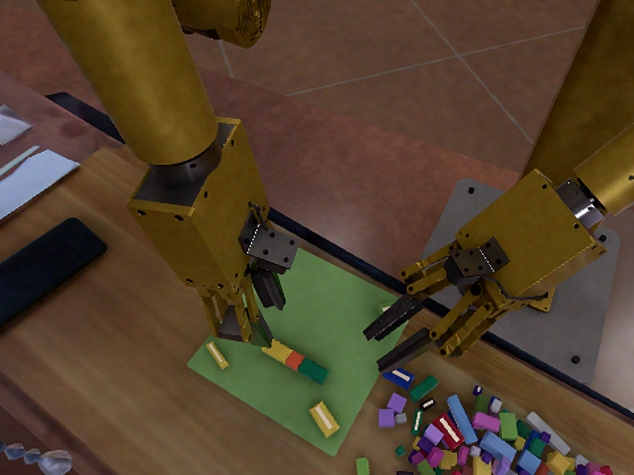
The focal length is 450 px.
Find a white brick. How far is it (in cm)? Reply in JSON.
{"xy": [559, 446], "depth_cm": 46.5}
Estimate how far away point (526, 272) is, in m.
0.374
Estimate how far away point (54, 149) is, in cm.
69.9
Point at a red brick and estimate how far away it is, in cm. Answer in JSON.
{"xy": [451, 429], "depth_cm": 45.8}
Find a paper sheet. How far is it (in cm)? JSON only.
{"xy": [20, 189], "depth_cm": 64.3}
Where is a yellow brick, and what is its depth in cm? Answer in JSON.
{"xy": [330, 426], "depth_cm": 46.3}
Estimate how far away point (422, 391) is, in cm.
48.5
